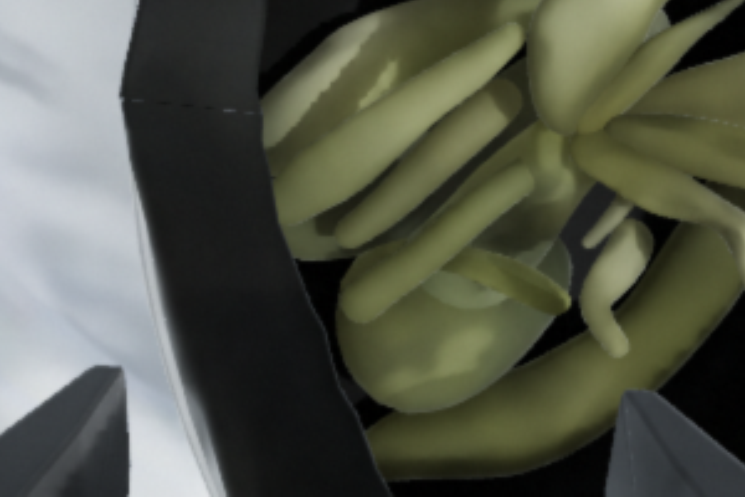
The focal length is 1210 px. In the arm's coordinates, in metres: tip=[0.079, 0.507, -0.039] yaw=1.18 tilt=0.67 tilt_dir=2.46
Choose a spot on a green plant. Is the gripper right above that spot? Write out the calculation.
Green plant: at (448, 284)
Where the gripper would land: (313, 406)
Error right in the picture ≈ 0.078 m
Error up in the picture ≈ 0.021 m
Picture right, in the arm's axes = (cos(yaw), sin(yaw)) = (cos(1.18), sin(1.18)) = (0.381, 0.925)
Picture up, in the arm's axes = (-sin(yaw), cos(yaw)) = (-0.925, 0.381)
Move = error right × picture right + error up × picture up = 0.078 × (0.381, 0.925) + 0.021 × (-0.925, 0.381) = (0.010, 0.080) m
Target = tip + move = (0.079, 0.507) + (0.010, 0.080) = (0.089, 0.587) m
Length of the move = √(0.010² + 0.080²) = 0.081 m
Lined up (within 0.02 m)? 0.081 ≥ 0.02, so no
